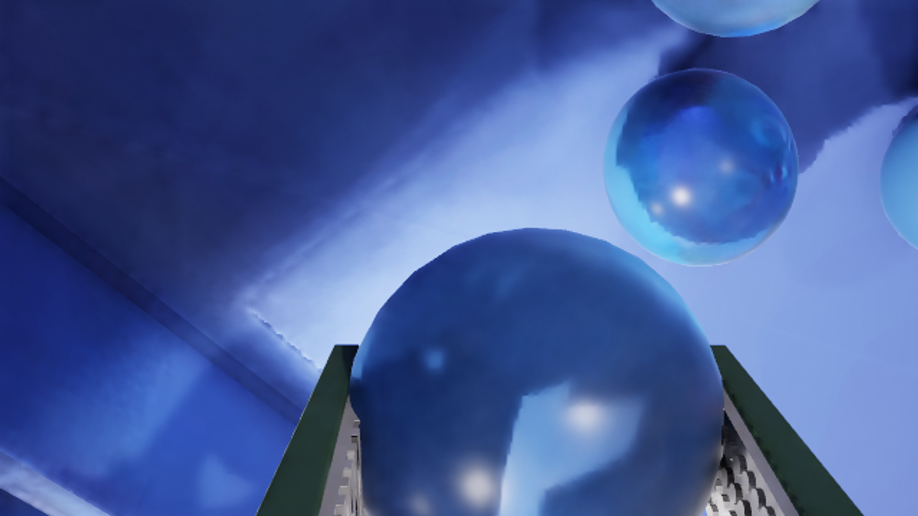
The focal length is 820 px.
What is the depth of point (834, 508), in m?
0.11
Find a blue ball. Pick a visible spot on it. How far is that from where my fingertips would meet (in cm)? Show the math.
Where the fingertips would meet: at (527, 394), depth ≈ 15.9 cm
Blue ball: at (732, 182), depth ≈ 25.0 cm
Forward = object depth − fingertip depth = 25.0 − 15.9 = 9.1 cm
Right of the fingertips ≈ 7.0 cm
Down from the fingertips ≈ -4.9 cm
Total distance = √(forward² + right² + down²) = √(9.1² + 7.0² + (-4.9)²) = 12.5 cm
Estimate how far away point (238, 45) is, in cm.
28.4
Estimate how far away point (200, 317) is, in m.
0.36
